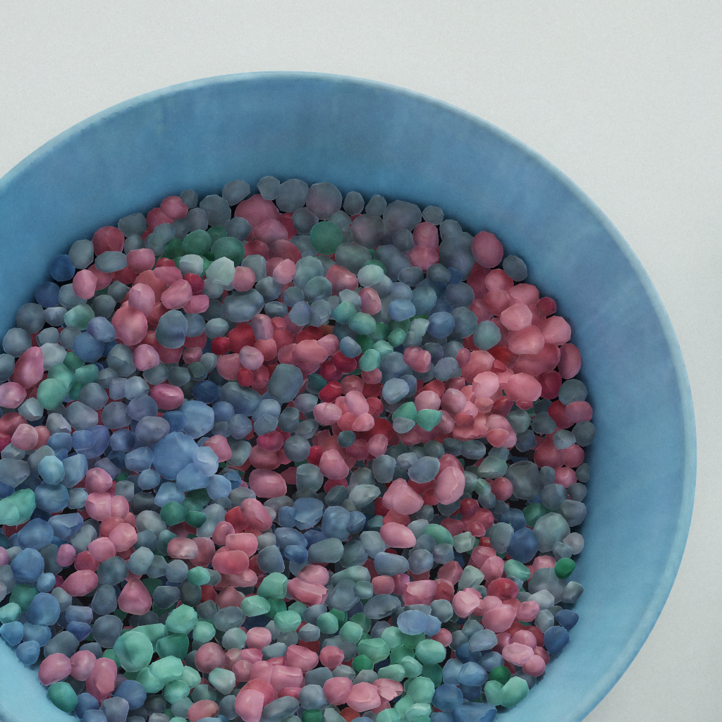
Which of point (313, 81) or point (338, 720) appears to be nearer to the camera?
point (338, 720)

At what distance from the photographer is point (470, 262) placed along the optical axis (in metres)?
0.480

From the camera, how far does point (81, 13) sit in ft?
1.800

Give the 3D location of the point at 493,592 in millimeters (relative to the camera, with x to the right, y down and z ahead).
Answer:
(30, 52, 453)

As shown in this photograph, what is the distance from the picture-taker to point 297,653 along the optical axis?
44.1cm

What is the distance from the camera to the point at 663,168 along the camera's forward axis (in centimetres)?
54.1

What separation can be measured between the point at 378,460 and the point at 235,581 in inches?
1.71

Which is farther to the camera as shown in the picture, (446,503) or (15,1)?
(15,1)

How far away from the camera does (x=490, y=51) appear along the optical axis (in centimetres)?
55.2

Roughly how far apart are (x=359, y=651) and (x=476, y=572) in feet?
0.111

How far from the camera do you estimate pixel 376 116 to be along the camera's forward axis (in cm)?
47.2

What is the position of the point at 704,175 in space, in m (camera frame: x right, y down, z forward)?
(0.092, -0.050, 0.541)

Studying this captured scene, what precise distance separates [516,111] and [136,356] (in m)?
0.140

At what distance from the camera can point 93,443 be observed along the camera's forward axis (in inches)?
18.02

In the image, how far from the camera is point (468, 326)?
474mm

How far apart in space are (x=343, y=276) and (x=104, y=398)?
0.206ft

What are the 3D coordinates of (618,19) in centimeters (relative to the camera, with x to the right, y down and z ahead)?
(7.1, -9.5, 55.9)

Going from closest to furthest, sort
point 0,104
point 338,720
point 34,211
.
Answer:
1. point 338,720
2. point 34,211
3. point 0,104

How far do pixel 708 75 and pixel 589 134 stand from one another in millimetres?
39

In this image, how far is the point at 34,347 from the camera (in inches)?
18.28

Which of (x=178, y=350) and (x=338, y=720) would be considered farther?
(x=178, y=350)

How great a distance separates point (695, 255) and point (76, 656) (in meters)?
0.201

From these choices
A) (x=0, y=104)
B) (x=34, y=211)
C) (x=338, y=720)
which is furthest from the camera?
(x=0, y=104)
